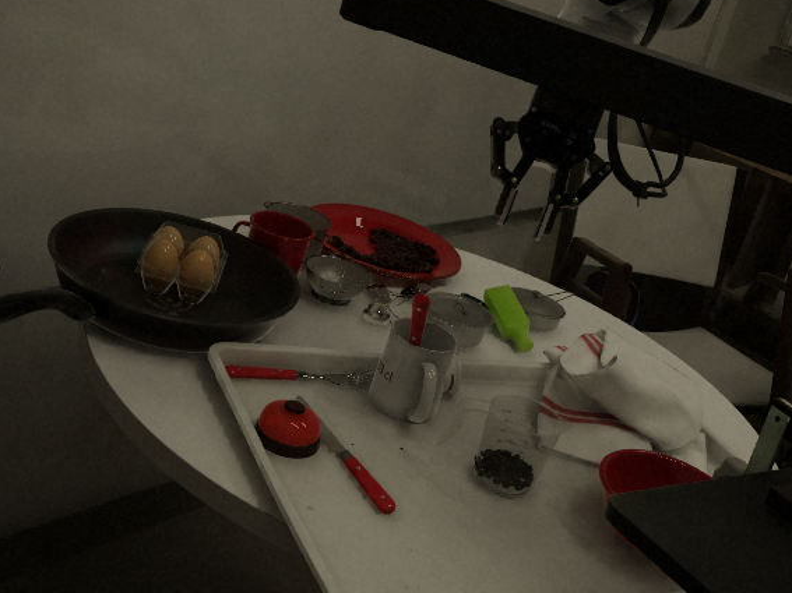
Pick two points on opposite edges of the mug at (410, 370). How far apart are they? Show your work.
Physical size ≈ 7.9 cm
Endpoints: (379, 360), (445, 382)
Size in pixels = √((445 - 379)² + (382 - 360)²) = 70 px
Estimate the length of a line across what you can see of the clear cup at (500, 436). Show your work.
Physical size ≈ 10.4 cm
Endpoints: (476, 475), (526, 396)
Size in pixels = √((526 - 476)² + (475 - 396)²) = 93 px
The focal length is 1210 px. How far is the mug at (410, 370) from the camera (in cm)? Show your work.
Depth = focal length × physical size / size in pixels = 1210 × 7.9 / 70 = 136.6 cm
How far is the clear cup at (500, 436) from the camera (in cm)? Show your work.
Depth = focal length × physical size / size in pixels = 1210 × 10.4 / 93 = 135.3 cm
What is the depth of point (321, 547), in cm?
110.8
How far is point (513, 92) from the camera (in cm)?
258.7
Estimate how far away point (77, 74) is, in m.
1.67
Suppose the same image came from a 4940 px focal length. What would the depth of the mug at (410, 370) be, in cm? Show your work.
Depth = focal length × physical size / size in pixels = 4940 × 7.9 / 70 = 557.5 cm
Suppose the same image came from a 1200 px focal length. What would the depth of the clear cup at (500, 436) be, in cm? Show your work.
Depth = focal length × physical size / size in pixels = 1200 × 10.4 / 93 = 134.2 cm
